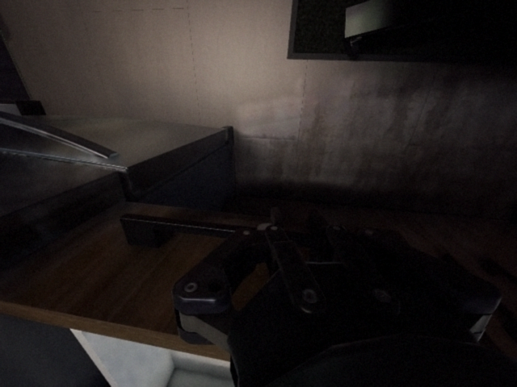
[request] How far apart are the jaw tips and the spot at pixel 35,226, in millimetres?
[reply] 264 millimetres from the fingertips.
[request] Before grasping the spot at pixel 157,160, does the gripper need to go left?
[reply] Yes.
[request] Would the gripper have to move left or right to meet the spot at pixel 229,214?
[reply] For the spot at pixel 229,214, it's left.
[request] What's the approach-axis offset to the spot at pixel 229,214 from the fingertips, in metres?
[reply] 0.078 metres in the pointing direction.
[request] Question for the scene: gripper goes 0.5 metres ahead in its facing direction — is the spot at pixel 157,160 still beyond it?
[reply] No.
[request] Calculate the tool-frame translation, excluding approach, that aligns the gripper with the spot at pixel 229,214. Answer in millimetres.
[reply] Shift 69 millimetres to the left and 33 millimetres down.
